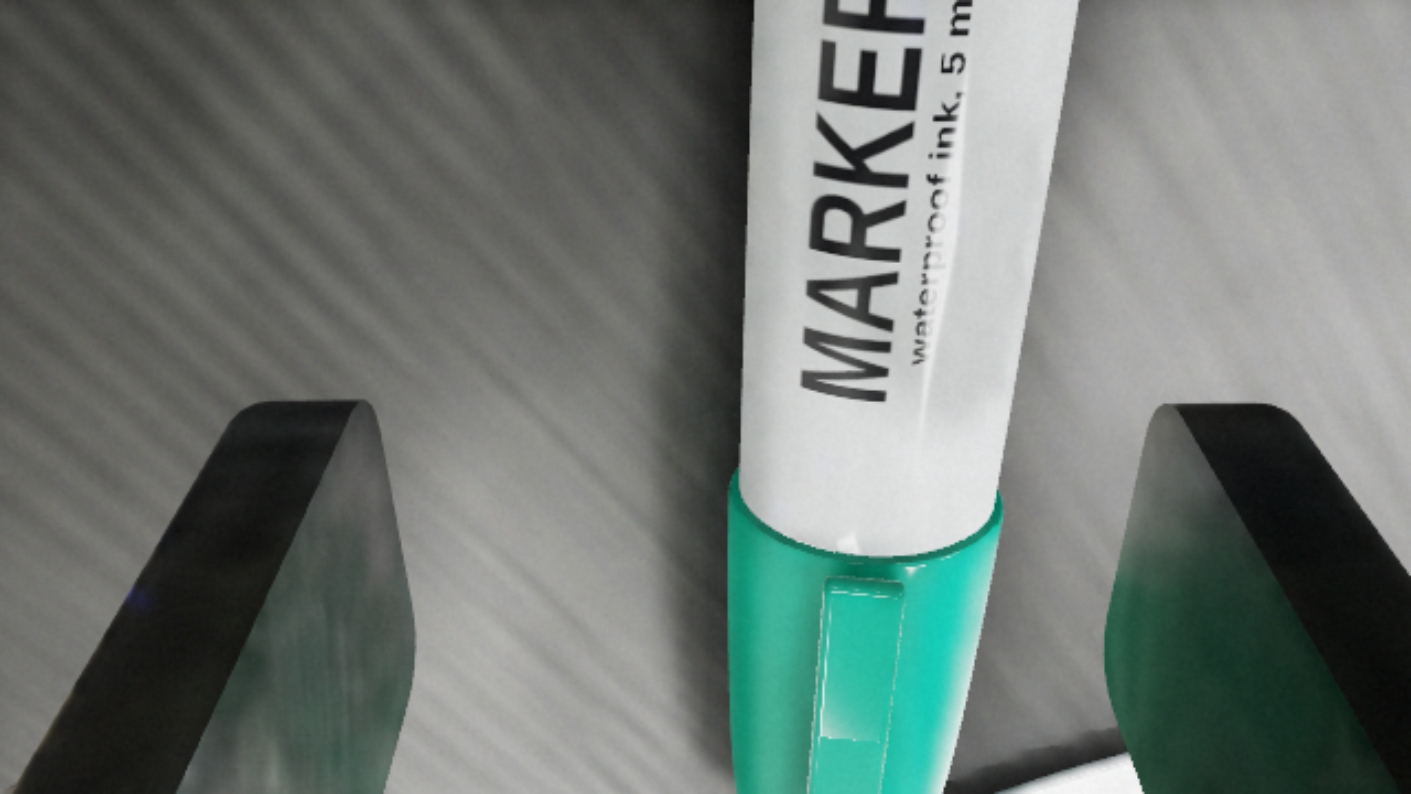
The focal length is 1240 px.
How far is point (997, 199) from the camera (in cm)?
7.9
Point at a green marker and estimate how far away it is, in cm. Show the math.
Position in the image: (849, 234)
Edge pixels: (745, 271), (1031, 279)
Apparent size = sqrt((1031 - 745)^2 + (279 - 271)^2) = 286 px
Actual size: about 2.0 cm
Depth = focal length * actual size / apparent size = 1240 * 2.0 / 286 = 8.7 cm
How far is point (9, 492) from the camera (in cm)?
11.3
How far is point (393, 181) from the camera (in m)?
0.097
